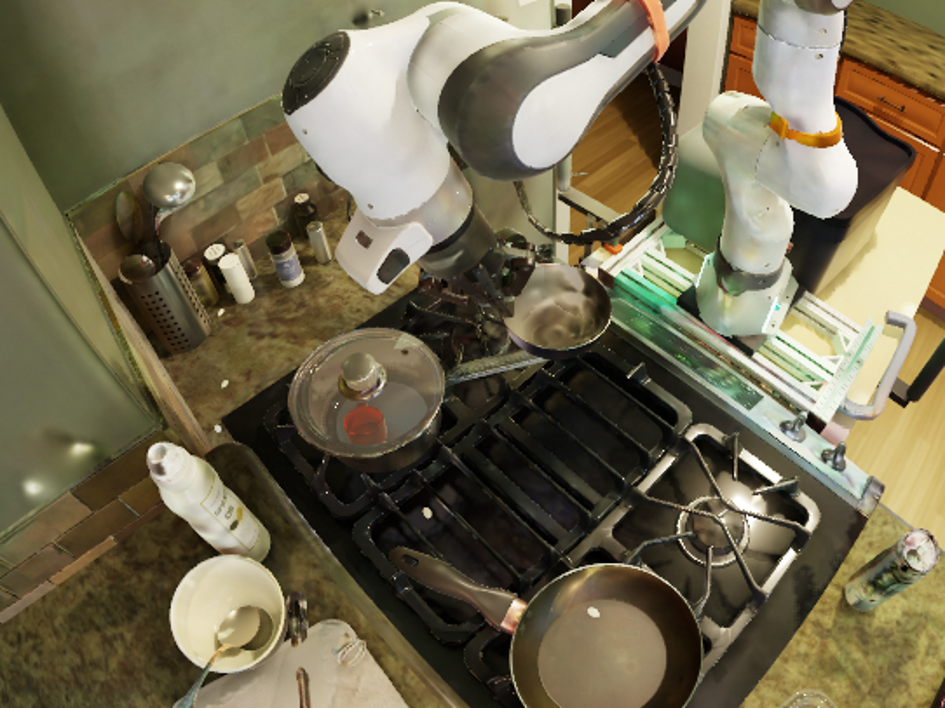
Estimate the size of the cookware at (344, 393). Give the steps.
Real span: about 18.9 cm
Opposite edges: (289, 393), (444, 393)
Apparent span = 444 - 289 = 155 px
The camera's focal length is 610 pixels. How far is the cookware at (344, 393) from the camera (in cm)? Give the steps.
Depth = focal length * real span / apparent span = 610 * 18.9 / 155 = 74.4 cm
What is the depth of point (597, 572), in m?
0.600
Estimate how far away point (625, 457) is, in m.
0.786
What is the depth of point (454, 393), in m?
0.894
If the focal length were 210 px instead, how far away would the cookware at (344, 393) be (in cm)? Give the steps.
Depth = focal length * real span / apparent span = 210 * 18.9 / 155 = 25.6 cm
